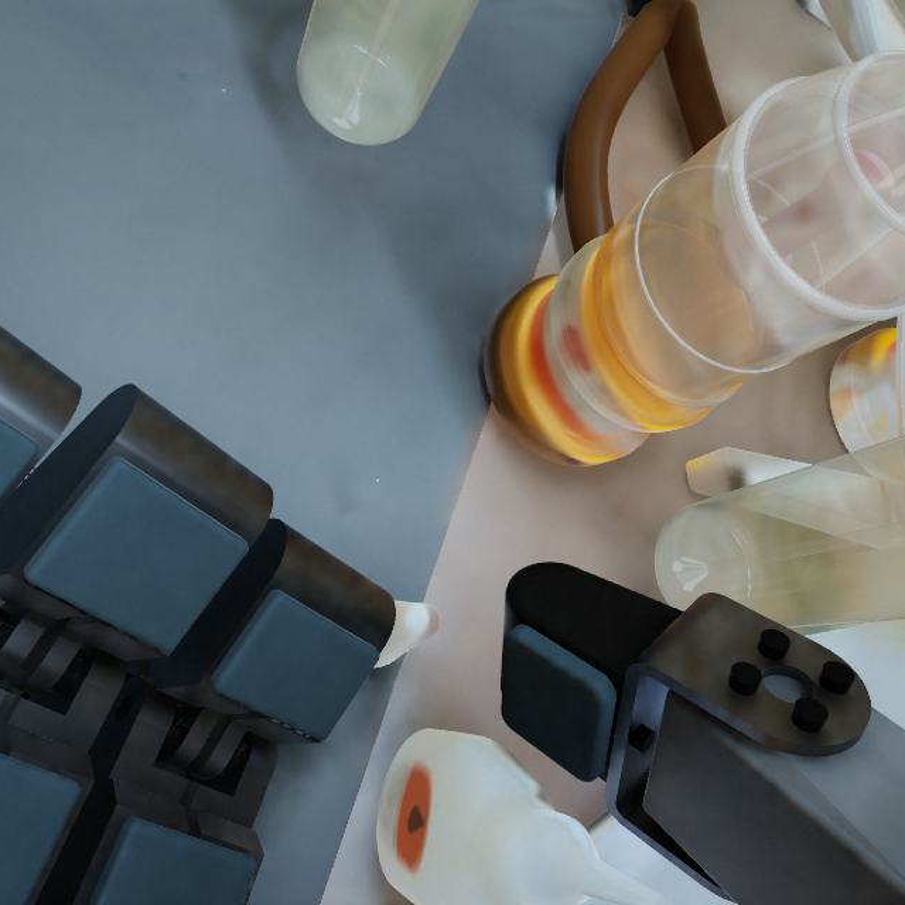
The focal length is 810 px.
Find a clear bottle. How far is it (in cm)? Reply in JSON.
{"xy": [709, 284], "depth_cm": 13.1}
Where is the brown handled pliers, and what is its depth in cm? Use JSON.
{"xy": [604, 103], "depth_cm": 21.9}
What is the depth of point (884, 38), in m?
0.177
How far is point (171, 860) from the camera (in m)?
0.108
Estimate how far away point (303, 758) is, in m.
0.161
